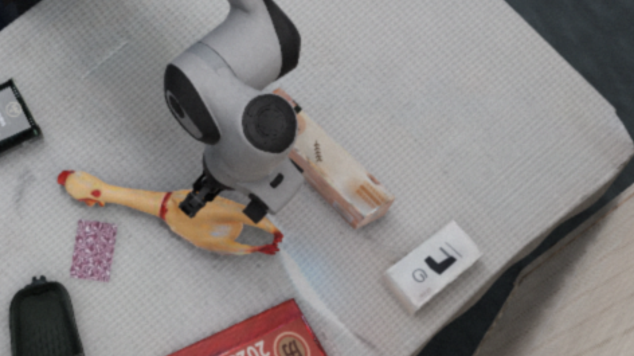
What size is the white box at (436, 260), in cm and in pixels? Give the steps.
Real size: about 13.9 cm
Edges: (395, 295), (468, 235)
Apparent size = sqrt((468 - 395)^2 + (295 - 235)^2) = 94 px
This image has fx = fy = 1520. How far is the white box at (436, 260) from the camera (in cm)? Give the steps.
Distance = focal length * real size / apparent size = 1520 * 13.9 / 94 = 224.8 cm
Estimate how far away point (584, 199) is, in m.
2.340
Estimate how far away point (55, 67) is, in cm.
229.2
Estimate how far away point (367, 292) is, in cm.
226.6
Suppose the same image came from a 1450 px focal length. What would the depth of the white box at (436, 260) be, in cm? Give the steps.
Distance = focal length * real size / apparent size = 1450 * 13.9 / 94 = 214.4 cm
